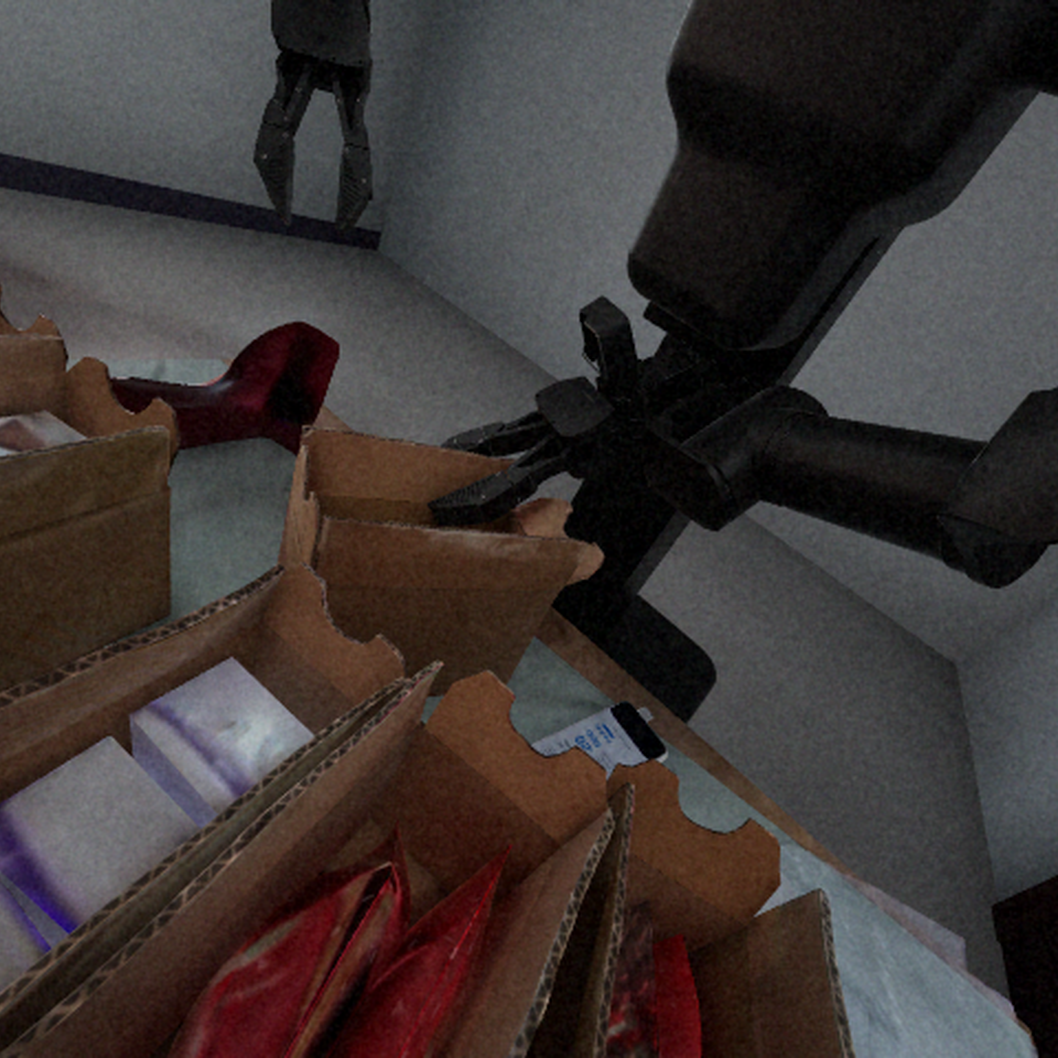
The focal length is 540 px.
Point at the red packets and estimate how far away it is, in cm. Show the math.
Position in the image: (415, 995)
Edges: (403, 941), (469, 980)
Size in pixels = √((469 − 403)² + (980 − 941)²) = 77 px
Actual size ≈ 3.7 cm
Depth = focal length × actual size / size in pixels = 540 × 3.7 / 77 = 25.9 cm
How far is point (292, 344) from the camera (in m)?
0.637
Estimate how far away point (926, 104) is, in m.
0.373
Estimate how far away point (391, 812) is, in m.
0.375
